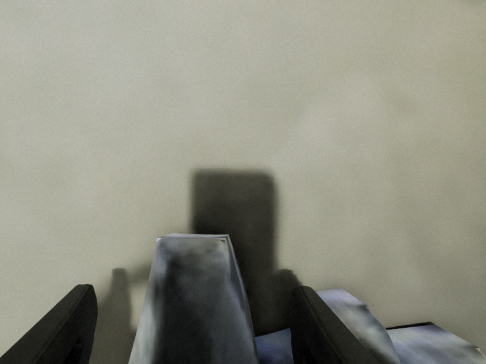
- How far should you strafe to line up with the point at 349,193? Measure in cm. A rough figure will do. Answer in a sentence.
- Seen from the wrist camera, the point at 349,193 is offset from the fingertips by 6 centimetres to the right.
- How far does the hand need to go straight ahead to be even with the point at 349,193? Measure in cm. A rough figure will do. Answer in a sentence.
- Along the gripper's pointing direction, the point at 349,193 lies ahead of the fingertips by 4 centimetres.
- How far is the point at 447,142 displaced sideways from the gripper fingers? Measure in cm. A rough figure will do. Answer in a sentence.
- Compared with the fingertips, the point at 447,142 sits off to the side by 10 centimetres to the right.
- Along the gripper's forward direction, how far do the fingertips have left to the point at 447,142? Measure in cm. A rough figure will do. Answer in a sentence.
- The forward distance from the fingertips along the gripper's axis to the point at 447,142 is 5 centimetres.
